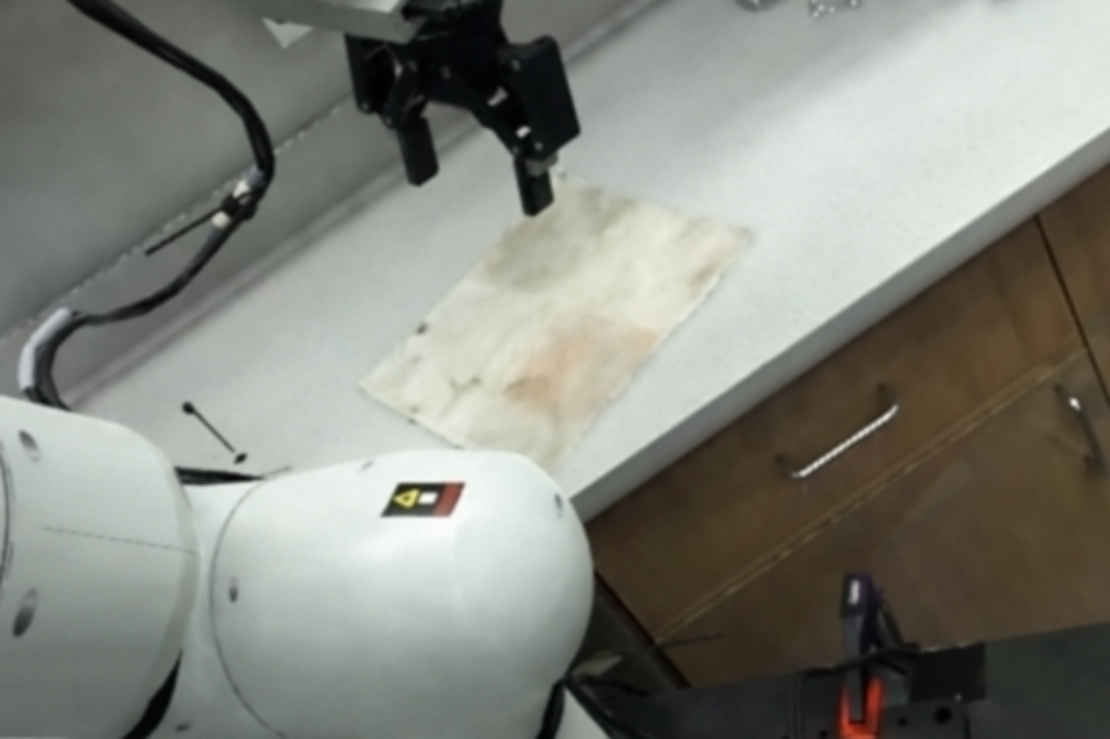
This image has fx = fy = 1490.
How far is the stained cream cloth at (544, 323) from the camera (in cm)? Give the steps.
Actual size ~ 28.7 cm
Endpoints: (445, 437), (649, 203)
Apparent size = sqrt((649 - 445)**2 + (437 - 203)**2) = 310 px
Depth = focal length * actual size / apparent size = 1490 * 28.7 / 310 = 137.9 cm
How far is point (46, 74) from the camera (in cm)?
146.5
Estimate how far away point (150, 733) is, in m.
0.559
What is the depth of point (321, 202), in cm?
161.8
